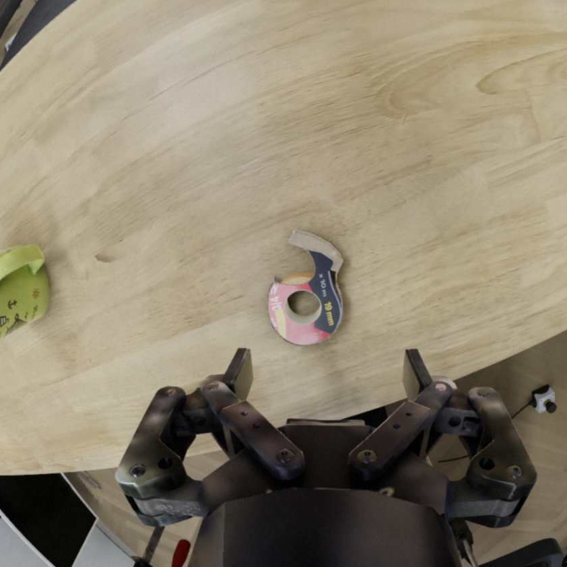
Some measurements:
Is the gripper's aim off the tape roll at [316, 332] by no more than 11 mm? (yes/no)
No.
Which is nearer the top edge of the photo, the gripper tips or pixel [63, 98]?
Pixel [63, 98].
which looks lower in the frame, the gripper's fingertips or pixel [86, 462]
Pixel [86, 462].
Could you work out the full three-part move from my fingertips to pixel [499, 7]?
154 mm to the right / 276 mm up / 96 mm forward.
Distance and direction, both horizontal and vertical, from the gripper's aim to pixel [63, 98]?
256 mm to the left / 205 mm up.
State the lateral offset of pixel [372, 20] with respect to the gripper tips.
36 mm to the right.
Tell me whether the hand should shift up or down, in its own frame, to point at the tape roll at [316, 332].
Down.
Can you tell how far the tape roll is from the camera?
273 mm.
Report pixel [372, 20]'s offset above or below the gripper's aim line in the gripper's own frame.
238 mm up.
